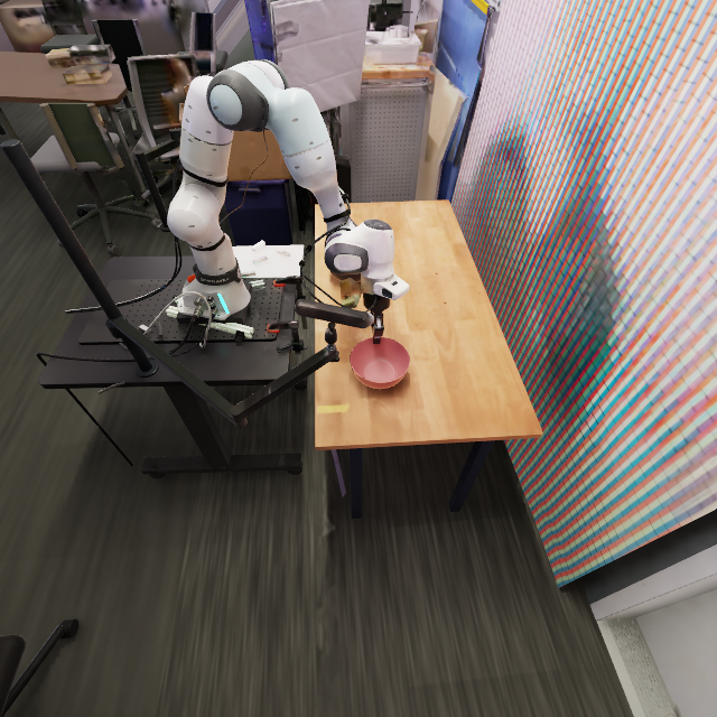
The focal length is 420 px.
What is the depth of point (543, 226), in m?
1.503
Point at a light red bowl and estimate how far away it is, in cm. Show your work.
Location: (390, 362)
Opposite edges: (350, 362), (409, 362)
Size in the image = 409 - 350 = 59 px
Actual size ≈ 16.8 cm
Depth = focal length · actual size / size in the image = 420 · 16.8 / 59 = 119.6 cm
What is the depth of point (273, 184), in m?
2.543
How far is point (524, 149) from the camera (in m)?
1.619
